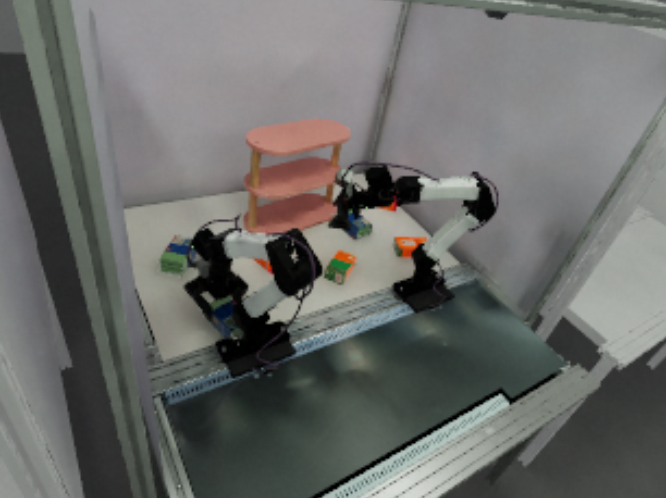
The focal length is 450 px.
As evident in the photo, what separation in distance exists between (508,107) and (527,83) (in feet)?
0.324

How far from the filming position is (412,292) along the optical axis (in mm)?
1513

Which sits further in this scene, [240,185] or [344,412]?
[240,185]

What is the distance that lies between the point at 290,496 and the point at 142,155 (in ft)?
3.926

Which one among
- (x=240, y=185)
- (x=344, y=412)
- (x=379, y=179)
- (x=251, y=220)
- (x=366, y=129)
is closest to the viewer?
(x=344, y=412)

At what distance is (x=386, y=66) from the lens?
6.195 feet

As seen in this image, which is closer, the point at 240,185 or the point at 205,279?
the point at 205,279

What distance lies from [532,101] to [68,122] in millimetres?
1309

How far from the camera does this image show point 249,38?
1.534 m

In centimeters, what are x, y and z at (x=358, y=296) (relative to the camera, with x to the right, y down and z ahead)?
(8.5, 15.9, 150.4)

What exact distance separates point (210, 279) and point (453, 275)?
89.3 cm

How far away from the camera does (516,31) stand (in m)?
1.363

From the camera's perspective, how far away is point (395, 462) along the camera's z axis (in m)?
1.115

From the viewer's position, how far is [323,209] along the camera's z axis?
1.834 metres

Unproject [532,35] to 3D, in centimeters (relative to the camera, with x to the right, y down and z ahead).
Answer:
(60.4, -64.8, 132.2)

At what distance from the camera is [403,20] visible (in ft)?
5.779

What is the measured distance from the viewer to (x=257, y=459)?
104.3 cm
